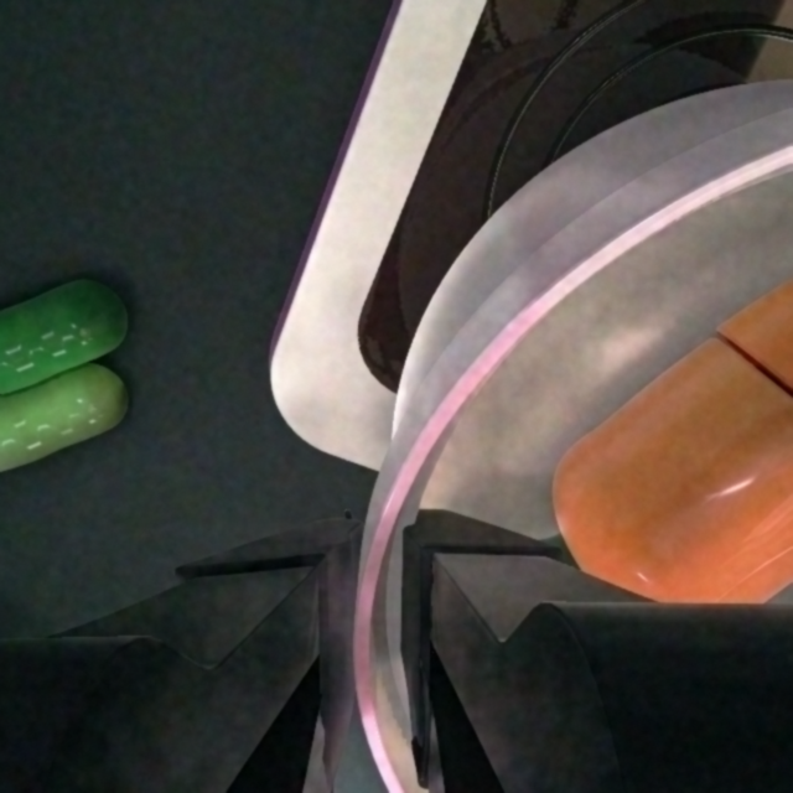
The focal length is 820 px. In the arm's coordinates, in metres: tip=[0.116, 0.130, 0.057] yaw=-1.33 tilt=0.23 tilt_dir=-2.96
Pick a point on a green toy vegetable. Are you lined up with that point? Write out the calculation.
Green toy vegetable: pixel (25, 332)
Going straight down, the gripper lands at: (391, 339)
Error right in the picture ≈ -0.085 m
Error up in the picture ≈ -0.006 m
Picture right, in the arm's axes = (cos(yaw), sin(yaw)) = (cos(-1.33), sin(-1.33)) = (0.238, -0.971)
Picture up, in the arm's axes = (-sin(yaw), cos(yaw)) = (0.971, 0.238)
Move = error right × picture right + error up × picture up = -0.085 × (0.238, -0.971) + (-0.006) × (0.971, 0.238) = (-0.026, 0.081) m
Goal = tip + move = (0.116, 0.130) + (-0.026, 0.081) = (0.090, 0.211) m
Length of the move = √((-0.026)² + 0.081²) = 0.085 m
Lined up (within 0.02 m)? 0.085 ≥ 0.02, so no
